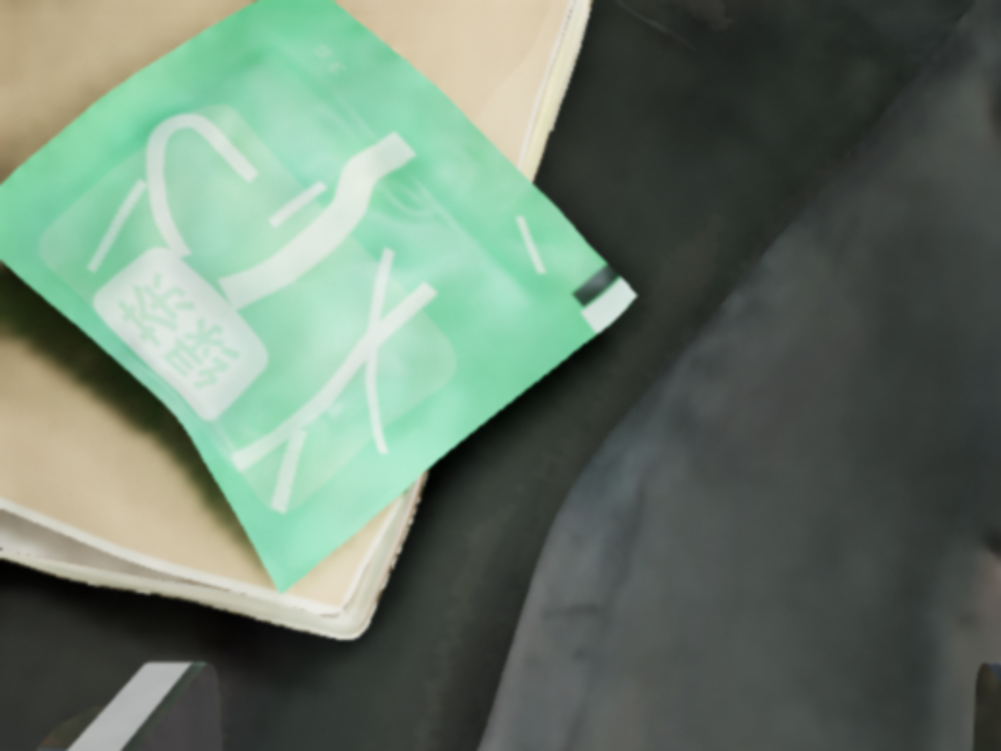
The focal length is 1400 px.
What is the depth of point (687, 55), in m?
0.29
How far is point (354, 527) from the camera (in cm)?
25.4
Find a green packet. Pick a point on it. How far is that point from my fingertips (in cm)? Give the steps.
Where the fingertips would meet: pixel (598, 720), depth: about 16.4 cm
Green packet: pixel (393, 315), depth: about 26.3 cm
Forward = object depth - fingertip depth = 26.3 - 16.4 = 9.9 cm
Right of the fingertips: about -4.1 cm
Down from the fingertips: about -5.3 cm
Straight-line distance = sqrt(forward^2 + right^2 + down^2) = sqrt(9.9^2 + (-4.1)^2 + (-5.3)^2) = 12.0 cm
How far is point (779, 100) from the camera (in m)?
0.28
